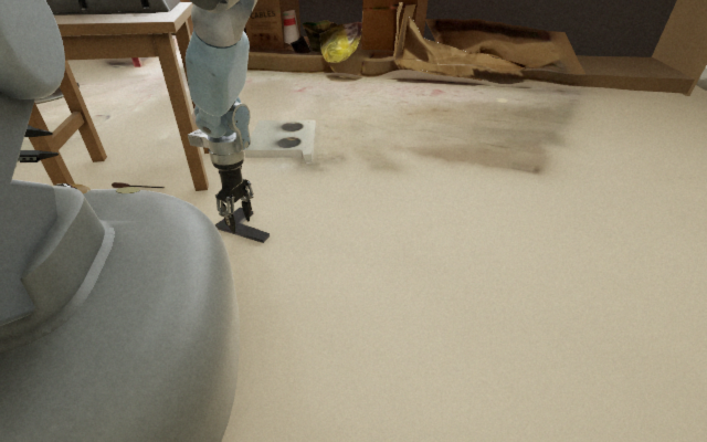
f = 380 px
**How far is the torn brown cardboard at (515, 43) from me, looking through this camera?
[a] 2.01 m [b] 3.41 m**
[a] 2.01 m

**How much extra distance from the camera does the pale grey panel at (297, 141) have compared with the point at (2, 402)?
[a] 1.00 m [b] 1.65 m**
[a] 1.00 m

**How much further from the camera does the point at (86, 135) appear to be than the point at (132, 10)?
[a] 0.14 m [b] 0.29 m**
[b] 0.29 m

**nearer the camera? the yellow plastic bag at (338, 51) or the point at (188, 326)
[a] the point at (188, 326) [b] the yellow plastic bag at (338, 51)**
[a] the point at (188, 326)

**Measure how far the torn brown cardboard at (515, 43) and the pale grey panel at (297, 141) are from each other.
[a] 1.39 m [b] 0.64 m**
[a] 1.39 m

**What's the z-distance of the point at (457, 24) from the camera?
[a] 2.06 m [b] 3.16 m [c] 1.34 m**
[a] 2.06 m

